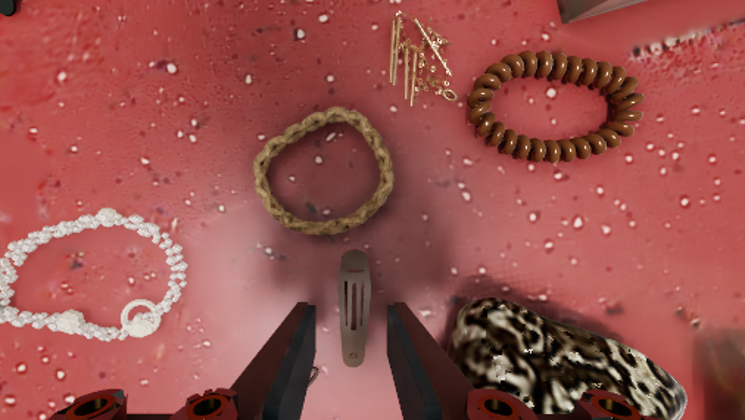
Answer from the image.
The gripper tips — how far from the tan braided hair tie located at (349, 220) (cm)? 4.4 centimeters
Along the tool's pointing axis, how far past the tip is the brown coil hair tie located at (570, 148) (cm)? 0.9 centimeters
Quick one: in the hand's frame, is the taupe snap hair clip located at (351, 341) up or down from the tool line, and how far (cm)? down by 1.2 centimeters
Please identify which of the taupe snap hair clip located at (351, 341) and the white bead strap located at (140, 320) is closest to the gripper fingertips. the taupe snap hair clip
